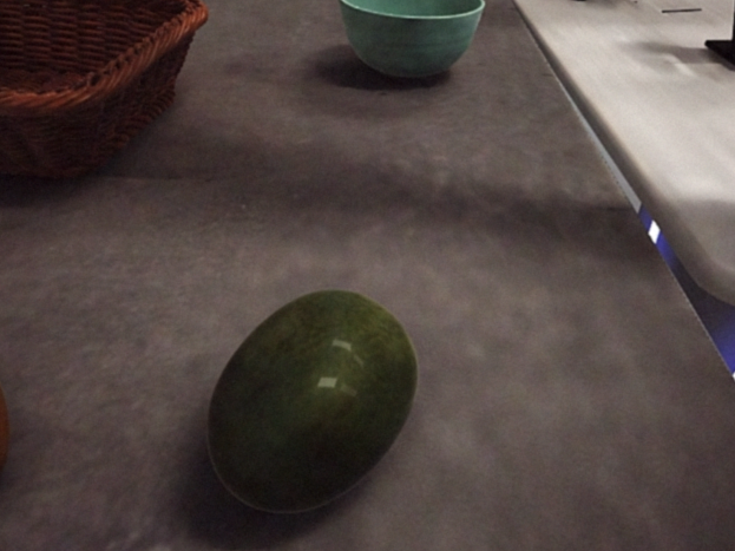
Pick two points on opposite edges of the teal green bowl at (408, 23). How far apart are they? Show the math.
Actual size ≈ 10.6 cm
Opposite edges: (344, 29), (476, 29)
Size in pixels = 476 - 344 = 132 px
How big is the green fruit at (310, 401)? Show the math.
Actual size ≈ 7.5 cm
Opposite edges: (231, 491), (390, 312)
Size in pixels = √((390 - 231)² + (491 - 312)²) = 239 px
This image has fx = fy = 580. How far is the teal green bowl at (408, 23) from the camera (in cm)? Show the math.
Distance = focal length × actual size / size in pixels = 580 × 10.6 / 132 = 46.6 cm
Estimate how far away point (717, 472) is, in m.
0.21
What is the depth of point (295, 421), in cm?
15.8
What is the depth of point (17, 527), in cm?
18.1
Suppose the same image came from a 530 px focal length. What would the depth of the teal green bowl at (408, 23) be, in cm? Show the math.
Distance = focal length × actual size / size in pixels = 530 × 10.6 / 132 = 42.6 cm
